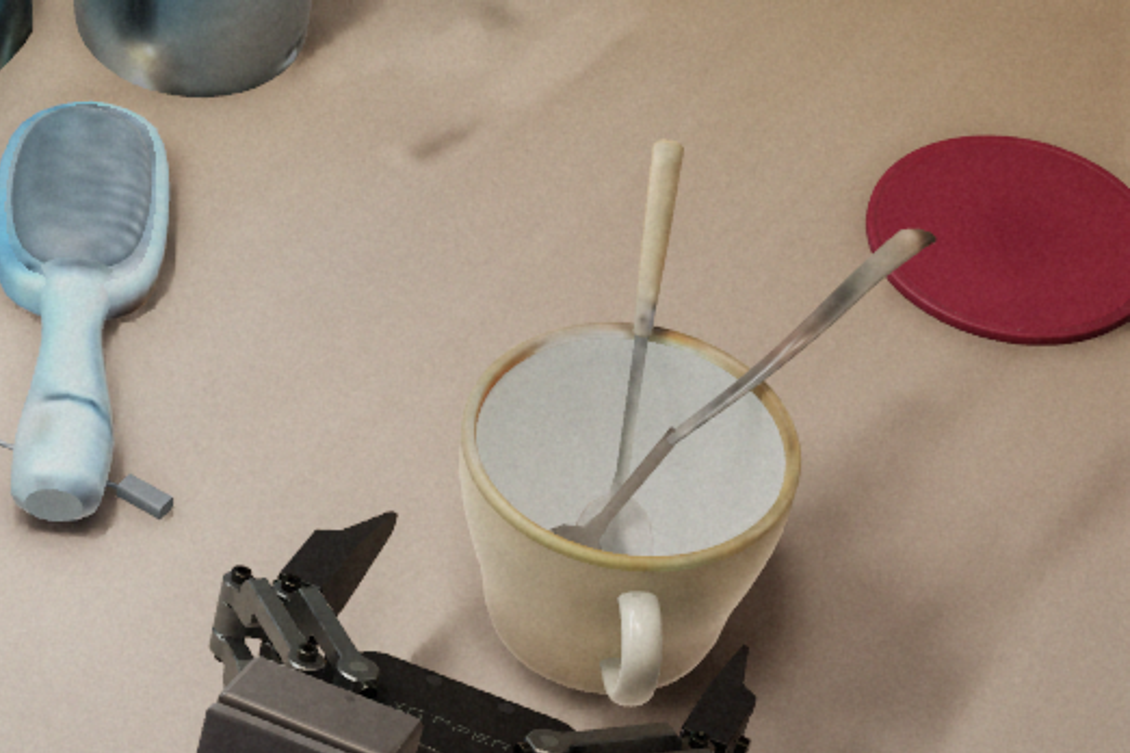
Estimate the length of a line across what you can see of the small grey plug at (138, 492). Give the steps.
True size ≈ 1.7 cm
Edge pixels: (119, 482), (169, 510)
Size in pixels = √((169 - 119)² + (510 - 482)²) = 57 px
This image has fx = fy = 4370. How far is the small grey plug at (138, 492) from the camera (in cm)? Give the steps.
Depth = focal length × true size / size in pixels = 4370 × 1.7 / 57 = 130.3 cm
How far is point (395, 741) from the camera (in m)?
0.950
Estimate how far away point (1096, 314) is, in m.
1.332
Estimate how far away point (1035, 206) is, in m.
1.365
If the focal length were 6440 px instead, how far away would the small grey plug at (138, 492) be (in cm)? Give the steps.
Depth = focal length × true size / size in pixels = 6440 × 1.7 / 57 = 192.1 cm
